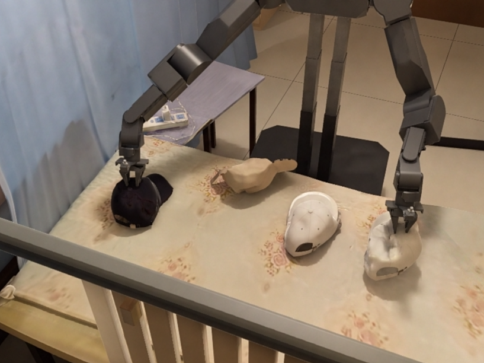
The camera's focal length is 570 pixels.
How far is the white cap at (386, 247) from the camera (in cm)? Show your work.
Real size ~ 15.6 cm
Edge pixels: (368, 240), (416, 259)
Size in the image = sqrt((416 - 368)**2 + (259 - 240)**2) = 52 px
Depth = focal length * real size / size in the image = 570 * 15.6 / 52 = 171.0 cm
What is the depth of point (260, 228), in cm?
197.3
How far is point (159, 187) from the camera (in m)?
2.071
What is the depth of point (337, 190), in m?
2.083
